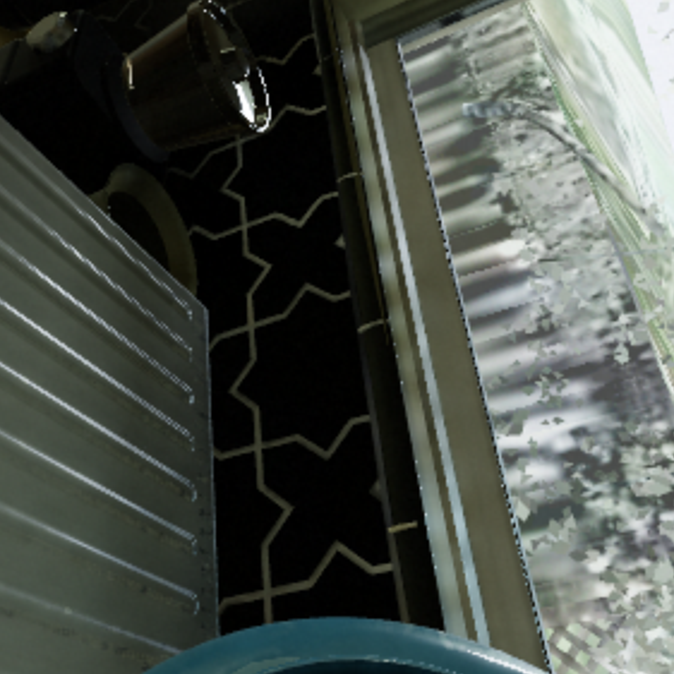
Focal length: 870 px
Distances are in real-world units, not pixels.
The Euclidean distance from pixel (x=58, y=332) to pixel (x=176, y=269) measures 34.1 cm.
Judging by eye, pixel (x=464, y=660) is 12.7 cm from the camera.
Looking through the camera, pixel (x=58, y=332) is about 39.3 cm away.
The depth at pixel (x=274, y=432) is 66.1 cm.
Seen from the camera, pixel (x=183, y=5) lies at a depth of 98.3 cm.
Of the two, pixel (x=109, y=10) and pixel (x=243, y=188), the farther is pixel (x=109, y=10).
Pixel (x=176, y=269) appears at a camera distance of 72.9 cm.
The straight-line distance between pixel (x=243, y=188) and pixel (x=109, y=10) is 42.4 cm.
